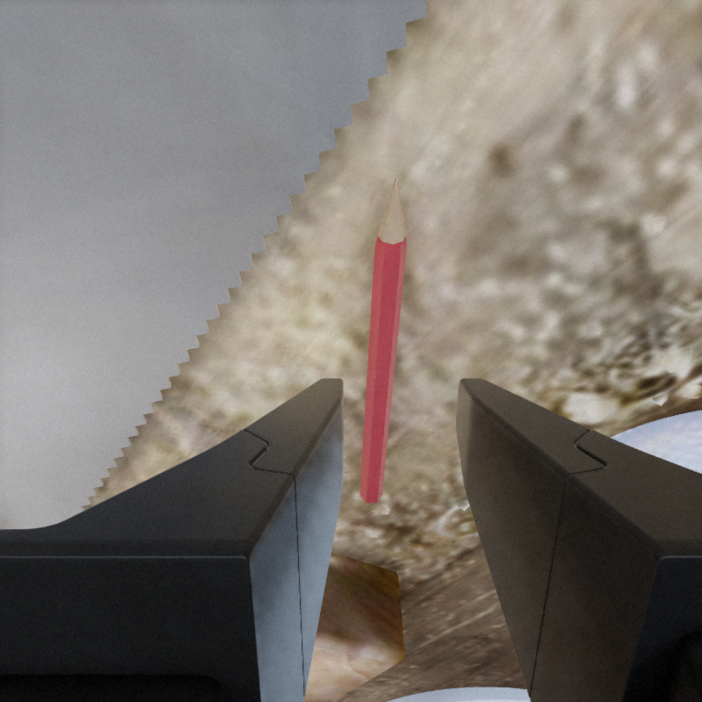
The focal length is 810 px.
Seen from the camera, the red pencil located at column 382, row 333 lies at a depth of 16.4 cm.
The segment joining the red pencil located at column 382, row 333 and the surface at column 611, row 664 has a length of 9.3 cm.
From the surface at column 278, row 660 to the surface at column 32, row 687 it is 2.5 cm.
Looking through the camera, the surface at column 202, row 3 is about 10.5 cm away.
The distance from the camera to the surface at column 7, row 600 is 7.2 cm.
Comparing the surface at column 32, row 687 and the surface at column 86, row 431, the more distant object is the surface at column 86, row 431.
